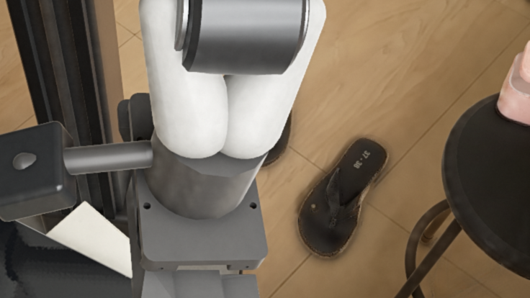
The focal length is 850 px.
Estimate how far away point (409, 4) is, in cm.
192.0
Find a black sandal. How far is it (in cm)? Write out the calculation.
Location: (325, 227)
Edges: (317, 184), (361, 204)
Size in the image = sqrt((361 - 317)**2 + (204 - 184)**2) = 48 px
Actual size ~ 9.1 cm
Distance = focal length * actual size / size in the image = 850 * 9.1 / 48 = 161.1 cm
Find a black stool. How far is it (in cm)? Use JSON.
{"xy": [479, 206], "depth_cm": 104.2}
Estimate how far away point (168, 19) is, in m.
0.37
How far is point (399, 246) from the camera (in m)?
1.58
